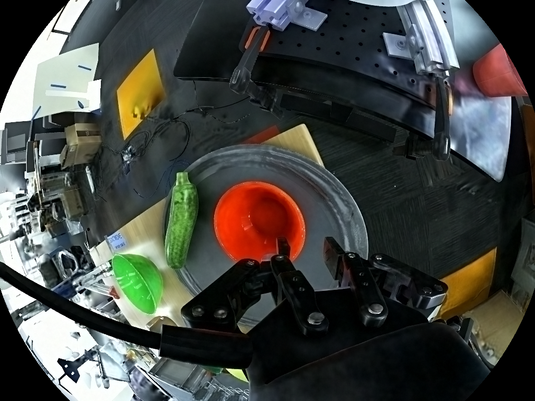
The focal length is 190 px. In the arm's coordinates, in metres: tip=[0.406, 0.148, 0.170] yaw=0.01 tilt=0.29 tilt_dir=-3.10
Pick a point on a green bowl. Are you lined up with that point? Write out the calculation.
Green bowl: at (148, 295)
Going straight down, the gripper lands at: (312, 216)
Offset right in the image: about -0.370 m
Offset up in the image: about -0.238 m
Image right, in the arm's axes = (cos(yaw), sin(yaw)) = (cos(0.01), sin(0.01)) = (1.000, 0.010)
Image up, in the arm's axes = (-sin(yaw), cos(yaw)) = (-0.010, 1.000)
Move = offset right * image right + offset up * image up = -0.370 * (1.000, 0.010) + (-0.238) * (-0.010, 1.000) = (-0.368, -0.242) m
Target = tip + move = (0.406, 0.148) + (-0.368, -0.242) = (0.038, -0.094) m
Length of the move = sqrt((-0.368)^2 + (-0.242)^2) = 0.440 m
Lined up (within 0.02 m)? 0.440 >= 0.02, so no
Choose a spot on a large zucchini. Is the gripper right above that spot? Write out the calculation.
Large zucchini: at (181, 211)
Going straight down, the gripper lands at: (312, 216)
Offset right in the image: about -0.181 m
Offset up in the image: about 0.004 m
Image right, in the arm's axes = (cos(yaw), sin(yaw)) = (cos(0.01), sin(0.01)) = (1.000, 0.010)
Image up, in the arm's axes = (-sin(yaw), cos(yaw)) = (-0.010, 1.000)
Move = offset right * image right + offset up * image up = -0.181 * (1.000, 0.010) + 0.004 * (-0.010, 1.000) = (-0.181, 0.002) m
Target = tip + move = (0.406, 0.148) + (-0.181, 0.002) = (0.225, 0.150) m
Length of the move = sqrt((-0.181)^2 + 0.002^2) = 0.181 m
Lined up (within 0.02 m)? 0.181 >= 0.02, so no
